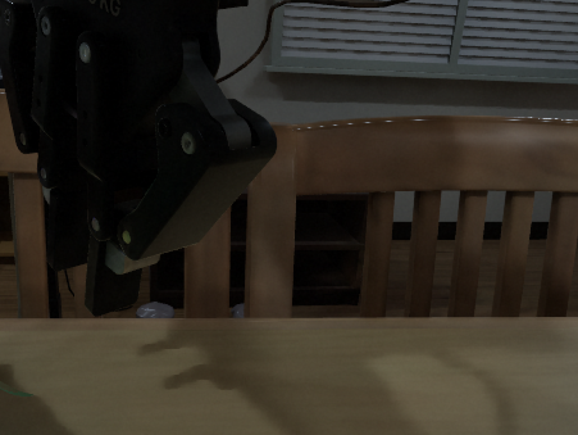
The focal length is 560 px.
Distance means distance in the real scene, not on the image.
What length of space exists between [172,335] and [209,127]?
0.190 meters

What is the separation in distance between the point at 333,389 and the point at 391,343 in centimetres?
6.3

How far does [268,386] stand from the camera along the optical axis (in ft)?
0.873

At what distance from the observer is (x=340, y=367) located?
29.0cm

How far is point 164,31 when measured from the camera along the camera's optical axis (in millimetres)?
147

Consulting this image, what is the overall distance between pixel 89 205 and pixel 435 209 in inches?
14.86

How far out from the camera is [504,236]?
21.14 inches

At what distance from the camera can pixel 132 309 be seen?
6.438 ft

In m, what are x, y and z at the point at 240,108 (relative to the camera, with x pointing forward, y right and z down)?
(0.160, -0.015, -0.031)

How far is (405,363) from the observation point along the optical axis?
30.0cm

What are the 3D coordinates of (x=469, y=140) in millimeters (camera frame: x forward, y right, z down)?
(503, 152, -64)

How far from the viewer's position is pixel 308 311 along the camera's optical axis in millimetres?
2088

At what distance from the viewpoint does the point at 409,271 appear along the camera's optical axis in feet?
1.695

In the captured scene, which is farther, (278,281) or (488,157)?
(488,157)

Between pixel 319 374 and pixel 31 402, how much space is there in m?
0.139

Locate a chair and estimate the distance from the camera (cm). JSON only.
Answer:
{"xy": [315, 161], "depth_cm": 44.7}
